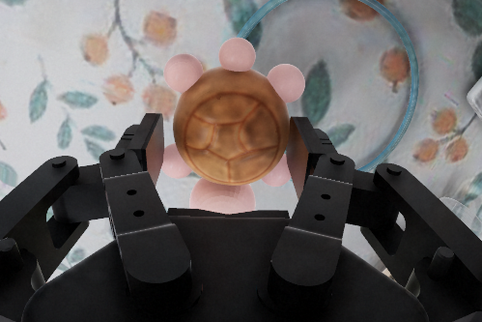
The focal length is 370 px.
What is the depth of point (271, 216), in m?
0.091
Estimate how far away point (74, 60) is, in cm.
21.5
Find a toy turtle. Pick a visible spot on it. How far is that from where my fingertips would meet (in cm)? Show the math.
Where the fingertips would meet: at (226, 138), depth ≈ 15.6 cm
Toy turtle: at (220, 149), depth ≈ 14.0 cm
Ahead = object depth - fingertip depth = 14.0 - 15.6 = -1.6 cm
Right of the fingertips ≈ -0.3 cm
Down from the fingertips ≈ 0.5 cm
Total distance = sqrt(ahead^2 + right^2 + down^2) = sqrt((-1.6)^2 + (-0.3)^2 + 0.5^2) = 1.7 cm
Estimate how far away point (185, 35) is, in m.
0.208
